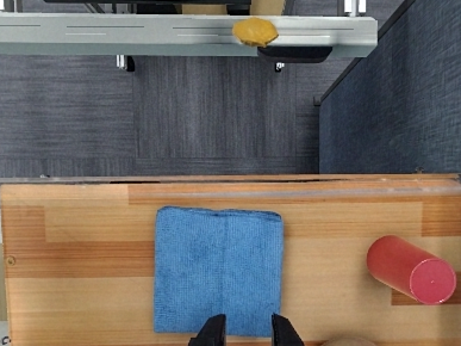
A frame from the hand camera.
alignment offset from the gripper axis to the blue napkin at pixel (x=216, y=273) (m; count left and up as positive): [+0.028, +0.026]
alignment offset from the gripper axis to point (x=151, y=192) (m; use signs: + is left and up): [+0.082, +0.093]
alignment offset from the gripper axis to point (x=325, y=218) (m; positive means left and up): [-0.065, +0.070]
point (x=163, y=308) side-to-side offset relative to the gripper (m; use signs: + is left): +0.071
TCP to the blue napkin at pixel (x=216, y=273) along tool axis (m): 0.036
